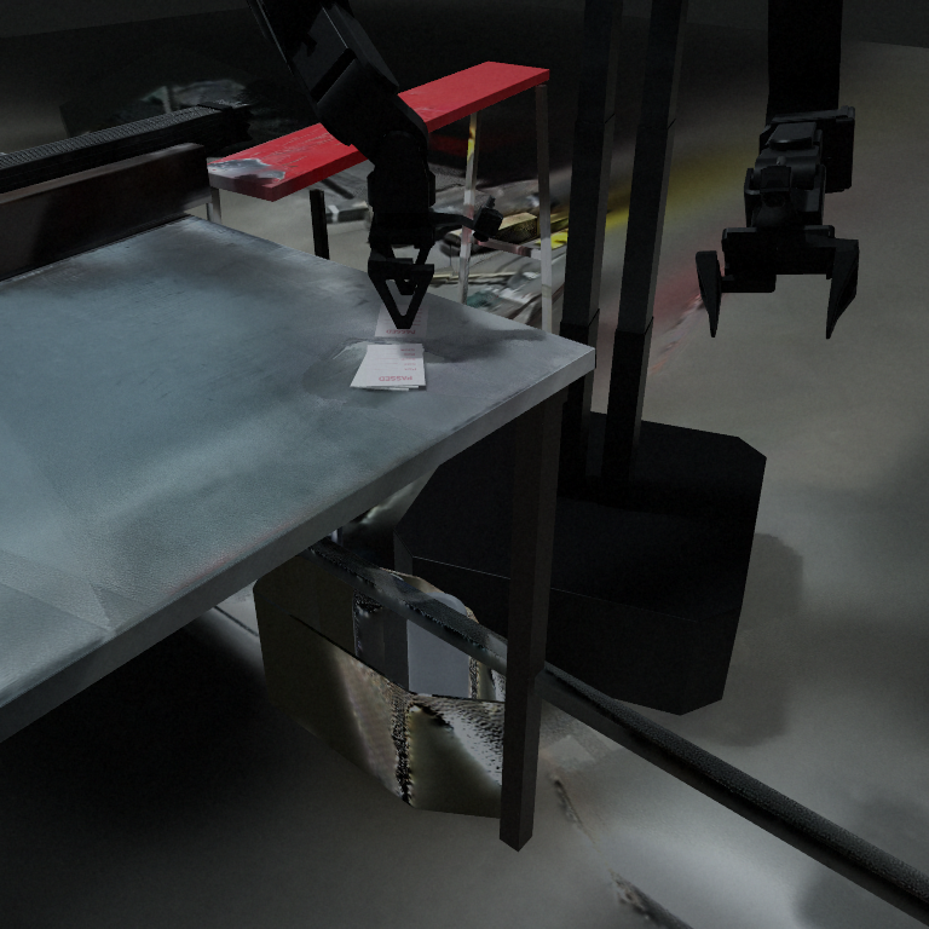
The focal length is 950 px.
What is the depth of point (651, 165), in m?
1.415
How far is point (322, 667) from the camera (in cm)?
148.8
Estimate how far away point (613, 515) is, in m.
1.725
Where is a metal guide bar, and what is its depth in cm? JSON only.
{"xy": [24, 215], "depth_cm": 119.0}
